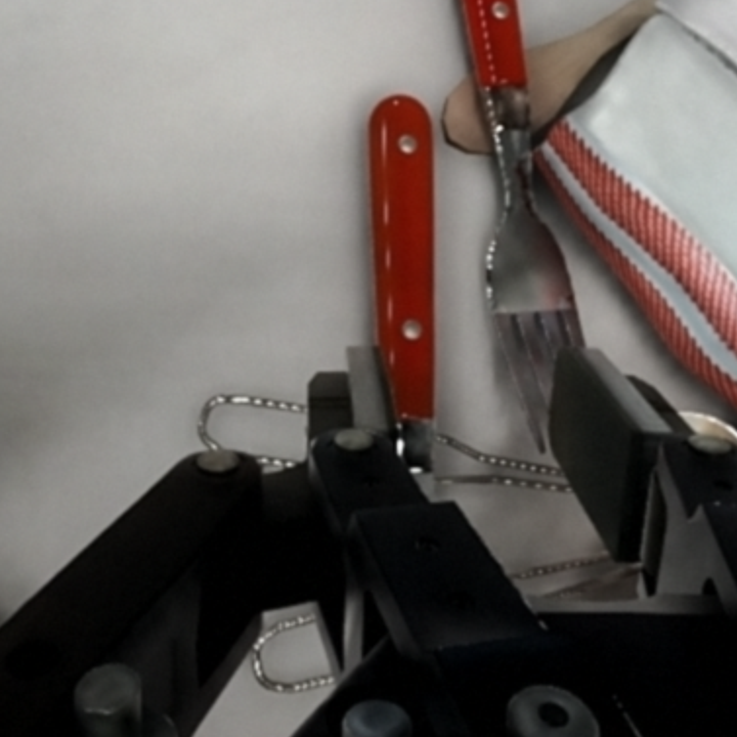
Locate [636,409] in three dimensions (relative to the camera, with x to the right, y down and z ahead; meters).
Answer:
(0.040, 0.006, 0.143)

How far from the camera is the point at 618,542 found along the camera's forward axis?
141mm

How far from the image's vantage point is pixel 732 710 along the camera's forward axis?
87mm

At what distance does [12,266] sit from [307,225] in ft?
0.250

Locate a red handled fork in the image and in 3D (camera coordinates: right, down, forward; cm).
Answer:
(501, 59), at (3.6, -8.6, 24.5)

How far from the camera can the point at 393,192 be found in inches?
9.12

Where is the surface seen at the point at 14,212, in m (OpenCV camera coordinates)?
(-0.089, -0.040, 0.216)

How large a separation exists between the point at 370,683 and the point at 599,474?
0.074 meters

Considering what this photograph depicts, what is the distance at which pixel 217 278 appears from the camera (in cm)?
22.7

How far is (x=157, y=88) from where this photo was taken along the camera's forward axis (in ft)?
0.761

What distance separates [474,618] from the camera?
85 millimetres

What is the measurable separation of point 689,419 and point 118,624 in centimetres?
17.8

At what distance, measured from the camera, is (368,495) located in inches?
4.44

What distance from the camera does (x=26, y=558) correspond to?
0.668 feet

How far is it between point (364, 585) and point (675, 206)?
15.5 centimetres
